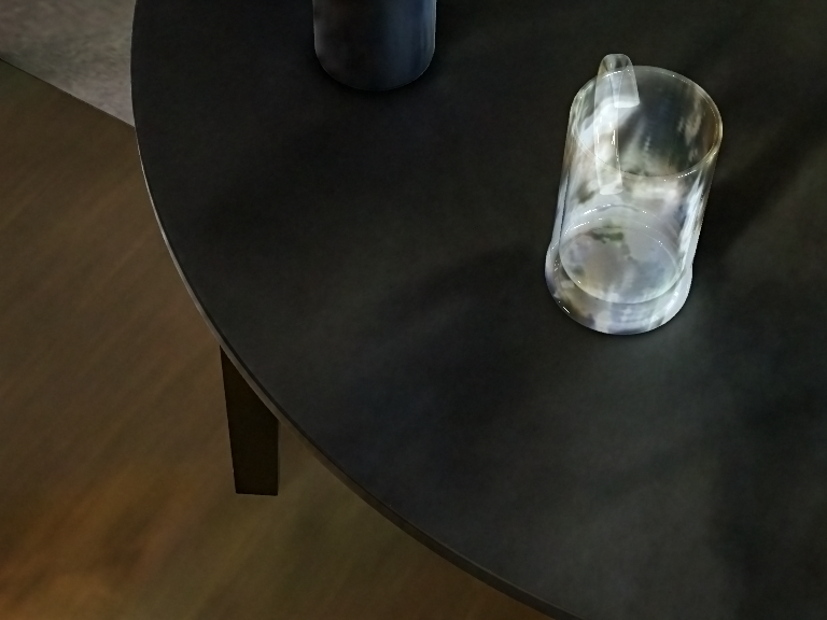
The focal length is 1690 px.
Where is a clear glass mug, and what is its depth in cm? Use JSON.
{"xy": [635, 237], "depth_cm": 101.1}
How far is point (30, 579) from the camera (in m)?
1.783
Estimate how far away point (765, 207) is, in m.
1.166
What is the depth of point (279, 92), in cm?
119.2
